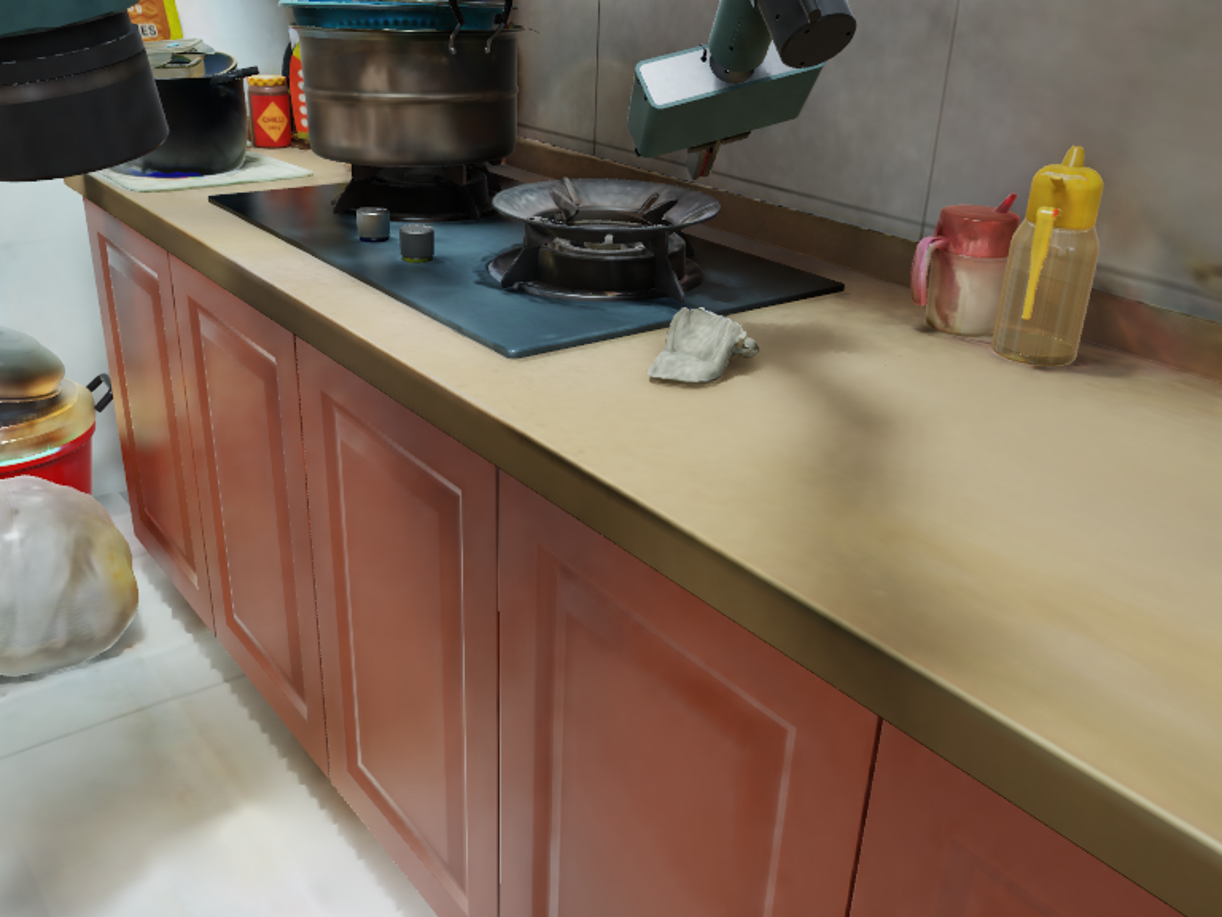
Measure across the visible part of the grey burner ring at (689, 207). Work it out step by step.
Physical span ≈ 23.7 cm
Edges: (496, 210), (720, 210)
Span in pixels = 720 − 496 = 224 px
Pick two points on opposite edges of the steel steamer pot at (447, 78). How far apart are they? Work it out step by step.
Physical span ≈ 26.3 cm
Edges: (305, 104), (516, 74)
Span in pixels = √((516 − 305)² + (104 − 74)²) = 213 px
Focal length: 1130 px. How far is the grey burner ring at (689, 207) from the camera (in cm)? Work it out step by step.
Depth = focal length × physical span / span in pixels = 1130 × 23.7 / 224 = 119.6 cm
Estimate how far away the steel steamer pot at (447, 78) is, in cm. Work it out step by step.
Depth = focal length × physical span / span in pixels = 1130 × 26.3 / 213 = 139.5 cm
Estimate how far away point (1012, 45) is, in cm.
112.0
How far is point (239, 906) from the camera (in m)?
1.425
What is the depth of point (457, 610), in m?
1.086
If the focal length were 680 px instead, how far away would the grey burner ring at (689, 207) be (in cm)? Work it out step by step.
Depth = focal length × physical span / span in pixels = 680 × 23.7 / 224 = 71.9 cm
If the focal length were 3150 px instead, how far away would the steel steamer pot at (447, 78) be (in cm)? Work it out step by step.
Depth = focal length × physical span / span in pixels = 3150 × 26.3 / 213 = 388.9 cm
